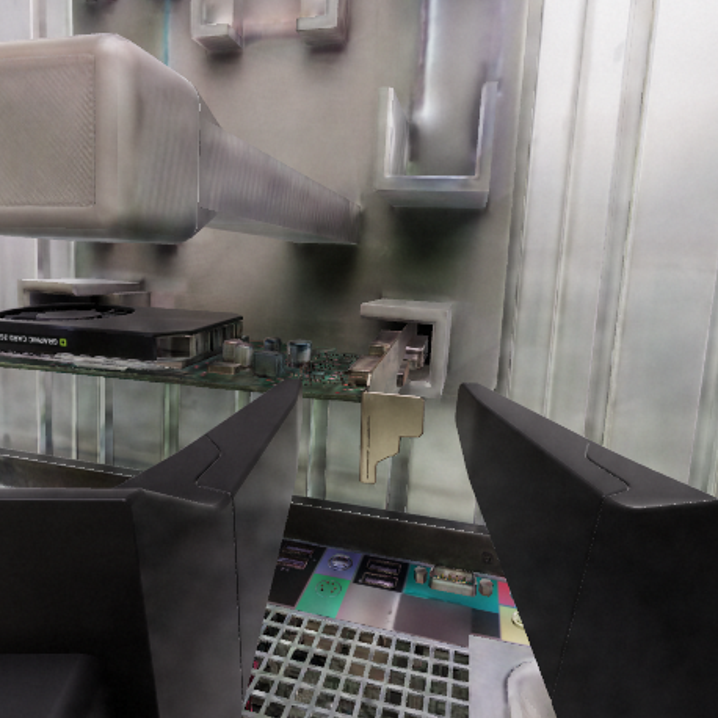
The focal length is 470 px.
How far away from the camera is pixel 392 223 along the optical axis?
0.629 ft

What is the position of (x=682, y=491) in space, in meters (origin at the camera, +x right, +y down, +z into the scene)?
(0.042, 0.016, 0.063)

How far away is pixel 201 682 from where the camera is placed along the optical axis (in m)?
0.05

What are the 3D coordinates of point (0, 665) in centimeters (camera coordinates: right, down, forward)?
(-2.8, 2.3, 3.9)

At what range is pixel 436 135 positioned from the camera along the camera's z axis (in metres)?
0.18

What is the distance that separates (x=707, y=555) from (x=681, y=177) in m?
0.18

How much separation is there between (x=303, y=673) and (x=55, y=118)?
157mm

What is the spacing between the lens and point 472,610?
0.18m

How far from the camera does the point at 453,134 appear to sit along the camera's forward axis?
0.587 feet

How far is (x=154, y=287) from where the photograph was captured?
22.6cm

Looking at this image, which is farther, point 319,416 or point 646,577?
point 319,416

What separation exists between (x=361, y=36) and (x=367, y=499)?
7.98 inches

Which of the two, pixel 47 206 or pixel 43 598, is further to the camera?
pixel 47 206

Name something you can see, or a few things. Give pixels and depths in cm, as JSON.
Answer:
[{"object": "gpu", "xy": [331, 373], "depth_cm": 15.8}]

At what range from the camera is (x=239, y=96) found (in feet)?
0.65

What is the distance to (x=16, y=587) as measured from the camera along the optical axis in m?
0.04

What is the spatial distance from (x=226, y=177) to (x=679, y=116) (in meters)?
0.17

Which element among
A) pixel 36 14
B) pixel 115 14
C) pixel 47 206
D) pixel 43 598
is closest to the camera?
pixel 43 598
